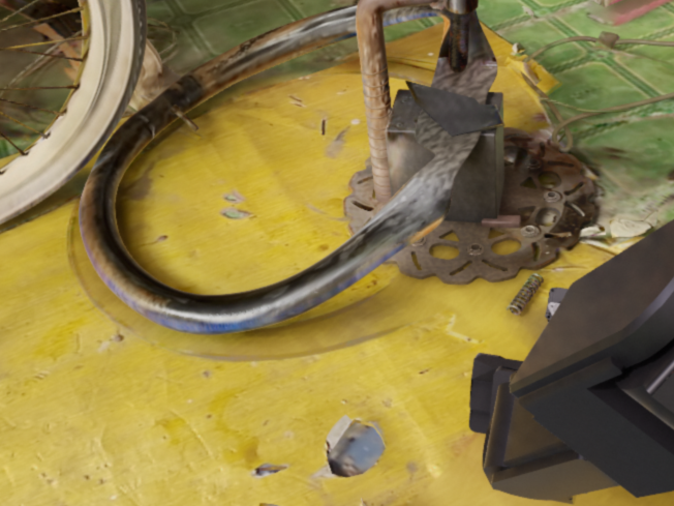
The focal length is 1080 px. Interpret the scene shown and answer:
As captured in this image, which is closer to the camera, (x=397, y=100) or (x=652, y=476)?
(x=652, y=476)

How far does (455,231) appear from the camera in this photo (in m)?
1.18

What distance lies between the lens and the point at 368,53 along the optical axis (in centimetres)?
109.5

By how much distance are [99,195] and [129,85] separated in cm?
12.6

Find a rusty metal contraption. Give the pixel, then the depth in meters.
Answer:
(386, 156), 1.185 meters

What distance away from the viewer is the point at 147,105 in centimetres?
134.7

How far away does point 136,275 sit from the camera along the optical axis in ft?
3.62

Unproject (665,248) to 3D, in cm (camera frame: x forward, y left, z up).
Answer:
(48.7, -15.0, 0.2)

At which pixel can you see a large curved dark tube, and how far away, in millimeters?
(436, 188), 1033 millimeters

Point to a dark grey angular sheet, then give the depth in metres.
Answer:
(438, 103), 1.134 metres

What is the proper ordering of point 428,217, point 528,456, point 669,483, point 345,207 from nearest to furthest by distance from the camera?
1. point 669,483
2. point 528,456
3. point 428,217
4. point 345,207

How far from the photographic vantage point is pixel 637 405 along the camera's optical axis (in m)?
0.52

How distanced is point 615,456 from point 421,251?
61.0 centimetres

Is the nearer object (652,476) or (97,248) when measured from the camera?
(652,476)

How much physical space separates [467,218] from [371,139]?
13.7cm

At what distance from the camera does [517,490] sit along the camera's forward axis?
0.71 m

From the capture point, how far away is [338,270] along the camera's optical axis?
3.321 ft

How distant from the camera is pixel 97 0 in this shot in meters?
1.12

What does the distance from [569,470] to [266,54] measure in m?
0.88

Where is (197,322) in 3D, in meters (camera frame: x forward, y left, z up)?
(1.055, 0.135, -0.067)
